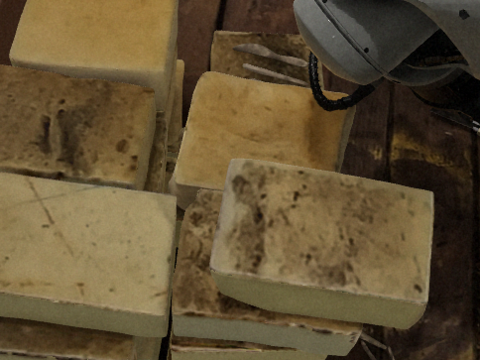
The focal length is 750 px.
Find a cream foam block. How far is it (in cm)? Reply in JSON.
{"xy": [274, 257], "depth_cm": 49.5}
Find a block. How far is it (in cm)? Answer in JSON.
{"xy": [31, 355], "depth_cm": 54.2}
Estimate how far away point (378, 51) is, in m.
0.451
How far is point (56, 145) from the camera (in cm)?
55.7
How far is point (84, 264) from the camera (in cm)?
52.3
